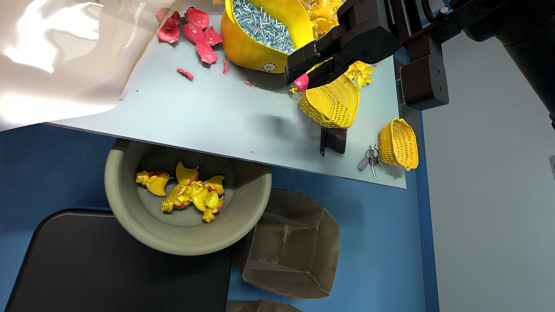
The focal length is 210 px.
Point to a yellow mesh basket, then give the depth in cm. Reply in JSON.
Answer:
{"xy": [319, 116], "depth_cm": 54.5}

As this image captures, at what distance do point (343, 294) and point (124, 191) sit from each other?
1678mm

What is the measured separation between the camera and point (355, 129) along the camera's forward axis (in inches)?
28.20

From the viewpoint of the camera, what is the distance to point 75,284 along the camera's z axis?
0.577m

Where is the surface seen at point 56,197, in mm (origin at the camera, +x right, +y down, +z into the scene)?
(-840, 157, 803)

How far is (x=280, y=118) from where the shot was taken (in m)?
0.539

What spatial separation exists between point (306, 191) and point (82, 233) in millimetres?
1189

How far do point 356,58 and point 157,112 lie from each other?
0.343 m

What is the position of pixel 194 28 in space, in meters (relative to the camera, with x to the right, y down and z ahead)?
(-0.166, -0.255, 0.424)

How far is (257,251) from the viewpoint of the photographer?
1.223 meters

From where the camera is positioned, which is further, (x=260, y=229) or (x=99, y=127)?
(x=260, y=229)

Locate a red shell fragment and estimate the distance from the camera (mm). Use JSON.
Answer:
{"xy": [209, 39], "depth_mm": 461}

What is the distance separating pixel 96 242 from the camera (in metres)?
0.615

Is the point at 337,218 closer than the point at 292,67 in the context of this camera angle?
No

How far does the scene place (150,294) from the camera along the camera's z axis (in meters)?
0.666

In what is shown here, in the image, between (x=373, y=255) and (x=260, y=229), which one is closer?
(x=260, y=229)

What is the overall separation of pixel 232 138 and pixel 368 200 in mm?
1785

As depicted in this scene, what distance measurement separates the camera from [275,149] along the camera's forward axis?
1.687 ft

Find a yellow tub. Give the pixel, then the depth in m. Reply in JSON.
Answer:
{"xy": [255, 56], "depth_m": 0.444}

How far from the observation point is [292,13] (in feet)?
1.697
